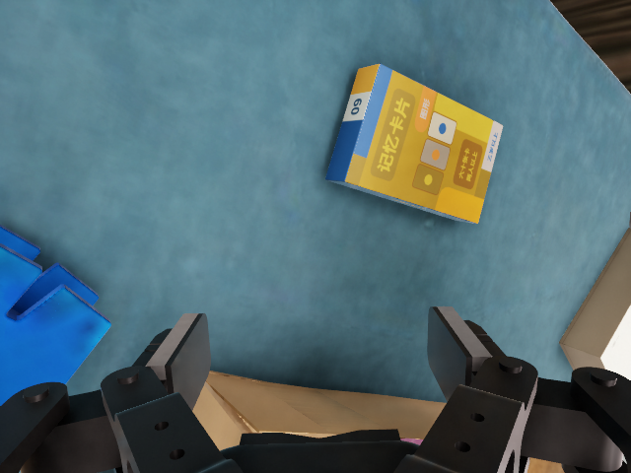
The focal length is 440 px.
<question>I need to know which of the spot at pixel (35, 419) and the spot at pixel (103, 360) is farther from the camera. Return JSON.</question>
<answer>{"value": "spot at pixel (103, 360)"}</answer>
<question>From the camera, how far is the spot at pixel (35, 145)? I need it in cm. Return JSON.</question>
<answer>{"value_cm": 22.7}</answer>
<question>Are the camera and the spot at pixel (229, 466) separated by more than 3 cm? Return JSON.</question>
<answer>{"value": true}</answer>
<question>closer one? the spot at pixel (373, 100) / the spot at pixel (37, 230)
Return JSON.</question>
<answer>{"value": "spot at pixel (37, 230)"}</answer>
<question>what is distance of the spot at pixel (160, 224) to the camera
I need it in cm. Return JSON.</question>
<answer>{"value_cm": 26.7}</answer>
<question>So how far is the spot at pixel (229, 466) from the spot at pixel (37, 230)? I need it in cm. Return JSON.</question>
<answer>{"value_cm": 21.7}</answer>
